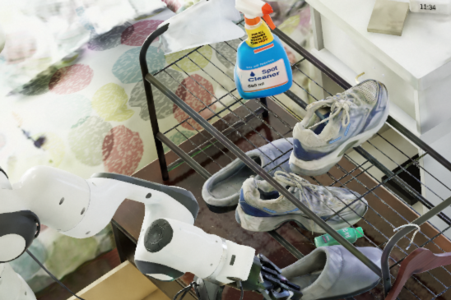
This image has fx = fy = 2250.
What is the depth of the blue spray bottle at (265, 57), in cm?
458.5
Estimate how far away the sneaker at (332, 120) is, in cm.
473.3
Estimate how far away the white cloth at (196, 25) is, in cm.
493.9
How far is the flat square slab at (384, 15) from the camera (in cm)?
565.7
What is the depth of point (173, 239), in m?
4.219
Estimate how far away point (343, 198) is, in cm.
465.9
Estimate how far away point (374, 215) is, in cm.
488.8
